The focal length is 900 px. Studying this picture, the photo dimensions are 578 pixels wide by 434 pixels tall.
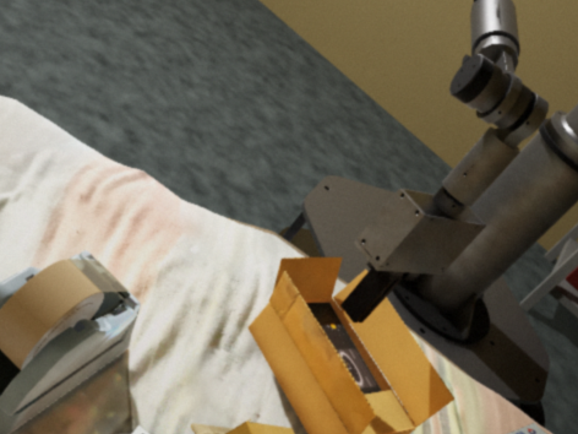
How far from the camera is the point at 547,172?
1522 millimetres

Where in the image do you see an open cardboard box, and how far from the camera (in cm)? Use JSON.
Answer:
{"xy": [330, 422], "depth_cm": 103.8}

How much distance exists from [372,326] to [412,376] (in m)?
0.082

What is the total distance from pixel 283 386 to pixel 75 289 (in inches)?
14.22

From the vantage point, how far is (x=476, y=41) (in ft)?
3.353

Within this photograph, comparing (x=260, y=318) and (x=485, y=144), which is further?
(x=260, y=318)

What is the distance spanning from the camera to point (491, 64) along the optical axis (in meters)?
0.929

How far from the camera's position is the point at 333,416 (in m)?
1.034

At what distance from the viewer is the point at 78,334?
32.55 inches

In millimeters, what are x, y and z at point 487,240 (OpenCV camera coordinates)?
(351, 42, 1604)

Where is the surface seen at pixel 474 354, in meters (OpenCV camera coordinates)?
(0.341, 0.253, 1.669)

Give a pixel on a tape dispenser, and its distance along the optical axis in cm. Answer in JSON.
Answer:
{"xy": [52, 302], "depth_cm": 80.0}

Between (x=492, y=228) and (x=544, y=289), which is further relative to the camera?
(x=544, y=289)

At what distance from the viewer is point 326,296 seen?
1.181 m

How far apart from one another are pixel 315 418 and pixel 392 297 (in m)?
0.624

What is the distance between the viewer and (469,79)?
0.923m

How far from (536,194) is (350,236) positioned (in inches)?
14.16

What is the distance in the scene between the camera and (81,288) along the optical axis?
0.821 metres

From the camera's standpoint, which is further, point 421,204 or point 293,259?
point 293,259
